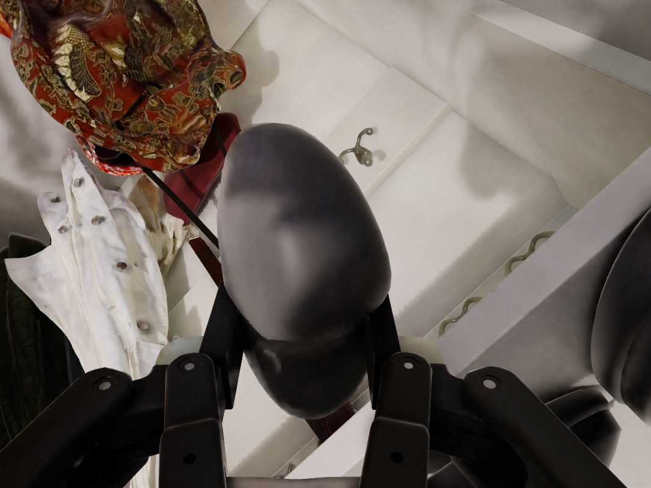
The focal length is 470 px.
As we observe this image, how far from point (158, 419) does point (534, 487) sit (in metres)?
0.085

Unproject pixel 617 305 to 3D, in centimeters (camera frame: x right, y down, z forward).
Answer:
(12.6, 2.7, 20.6)

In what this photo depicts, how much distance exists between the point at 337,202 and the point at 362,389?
1.612ft

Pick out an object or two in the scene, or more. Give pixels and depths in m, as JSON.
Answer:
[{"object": "bag", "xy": [121, 166], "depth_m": 0.820}, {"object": "white jacket", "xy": [99, 247], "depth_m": 0.747}]

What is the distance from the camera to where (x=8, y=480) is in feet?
0.288

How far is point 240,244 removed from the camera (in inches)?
4.81

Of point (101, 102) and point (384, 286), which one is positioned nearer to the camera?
point (384, 286)

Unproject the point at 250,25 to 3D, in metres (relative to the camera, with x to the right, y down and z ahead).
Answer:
(-0.169, -0.490, 1.051)

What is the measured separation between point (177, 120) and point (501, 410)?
28.98 inches

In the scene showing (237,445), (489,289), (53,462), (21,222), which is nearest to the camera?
(53,462)

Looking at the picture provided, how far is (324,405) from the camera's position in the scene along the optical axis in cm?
15.9

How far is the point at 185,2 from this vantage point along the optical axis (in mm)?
775

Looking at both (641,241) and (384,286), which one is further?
(641,241)

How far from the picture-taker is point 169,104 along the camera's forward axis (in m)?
0.725

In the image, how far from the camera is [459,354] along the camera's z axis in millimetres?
210

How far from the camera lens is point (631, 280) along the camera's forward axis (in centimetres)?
19.1

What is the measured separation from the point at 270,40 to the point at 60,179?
0.579 metres

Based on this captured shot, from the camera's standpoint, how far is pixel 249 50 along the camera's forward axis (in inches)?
39.98
